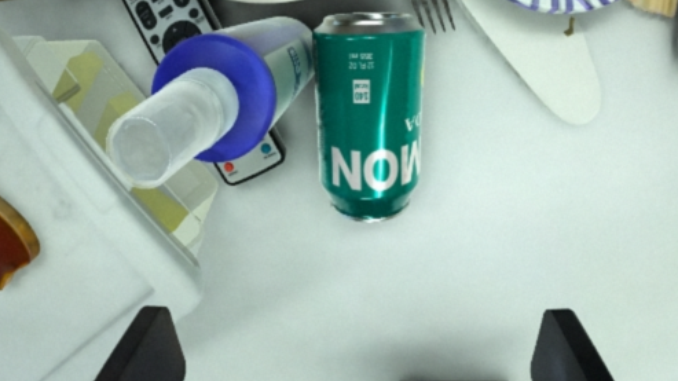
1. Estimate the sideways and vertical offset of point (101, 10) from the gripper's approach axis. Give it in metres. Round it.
Move the gripper 0.19 metres left and 0.10 metres up.
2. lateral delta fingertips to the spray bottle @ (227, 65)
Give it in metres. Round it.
Best guess: 0.05 metres left.
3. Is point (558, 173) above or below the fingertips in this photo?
Point (558, 173) appears above the fingertips in the photo.
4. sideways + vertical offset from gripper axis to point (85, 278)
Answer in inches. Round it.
The alignment correction needed for point (85, 278) in the tool frame is 6 inches left and 2 inches down.
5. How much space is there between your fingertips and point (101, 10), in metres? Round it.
0.30 metres, roughly.
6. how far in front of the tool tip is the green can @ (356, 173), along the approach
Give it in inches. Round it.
About 6 inches.
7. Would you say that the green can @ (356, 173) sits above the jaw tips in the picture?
Yes.
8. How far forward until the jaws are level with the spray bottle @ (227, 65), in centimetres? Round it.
Around 7 centimetres to go.
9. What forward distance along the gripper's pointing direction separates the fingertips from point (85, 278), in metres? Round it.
Something like 0.09 metres.
